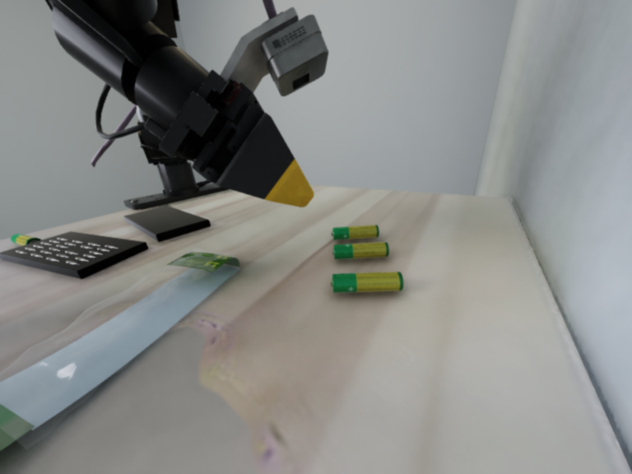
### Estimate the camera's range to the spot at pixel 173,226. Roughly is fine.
approx. 12 in

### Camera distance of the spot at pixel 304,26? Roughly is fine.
approx. 6 in

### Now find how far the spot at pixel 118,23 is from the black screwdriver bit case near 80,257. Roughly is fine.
approx. 8 in

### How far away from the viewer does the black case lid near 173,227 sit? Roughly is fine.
approx. 11 in

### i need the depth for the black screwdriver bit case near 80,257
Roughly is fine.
approx. 9 in

